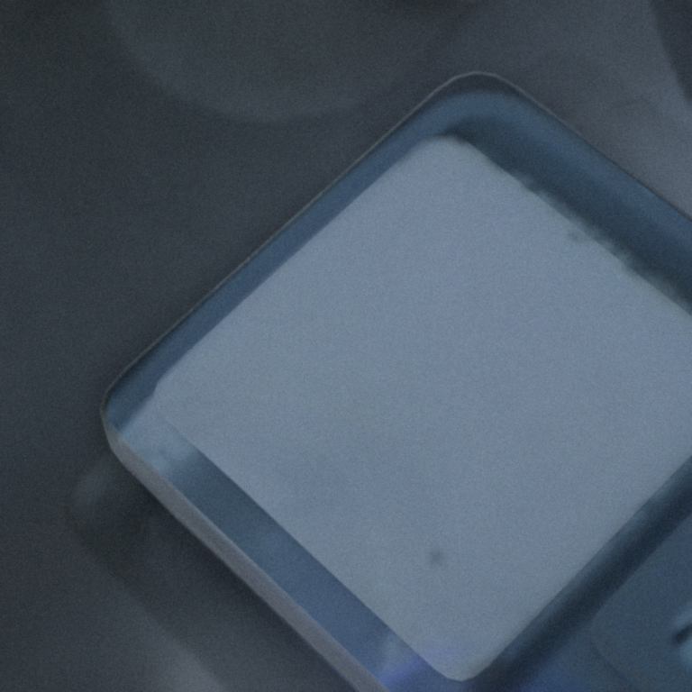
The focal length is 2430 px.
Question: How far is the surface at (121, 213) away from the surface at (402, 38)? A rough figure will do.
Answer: Roughly 0.08 m.

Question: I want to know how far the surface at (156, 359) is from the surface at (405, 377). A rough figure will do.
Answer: Roughly 0.05 m.

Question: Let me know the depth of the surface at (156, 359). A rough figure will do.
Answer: Roughly 0.53 m.

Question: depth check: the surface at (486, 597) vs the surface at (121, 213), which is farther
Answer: The surface at (121, 213).

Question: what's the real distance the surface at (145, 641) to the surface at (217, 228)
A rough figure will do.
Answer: Roughly 0.10 m.

